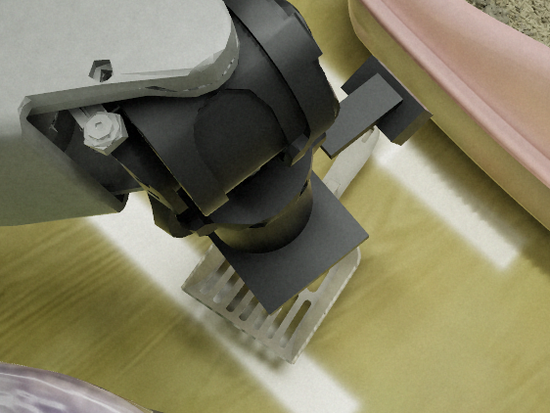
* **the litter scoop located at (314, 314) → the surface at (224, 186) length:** 28.2 centimetres.
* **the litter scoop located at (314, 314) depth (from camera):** 47.8 centimetres.
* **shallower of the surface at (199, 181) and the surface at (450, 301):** The surface at (199, 181).
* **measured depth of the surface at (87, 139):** 18.8 centimetres.
